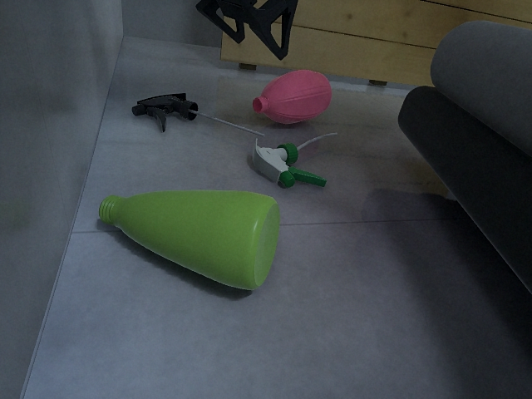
Question: Please compute the straight-line distance between the black trigger sprayer at (164,107) and the green spray bottle at (219,224).
[A] 34.5 cm
[B] 16.7 cm
[C] 71.2 cm
[D] 146.9 cm
Answer: [A] 34.5 cm

Question: Do you know how wide the pink spray bottle at (304,86) is?
[A] 7.8 cm
[B] 15.5 cm
[C] 3.9 cm
[D] 2.0 cm
Answer: [A] 7.8 cm

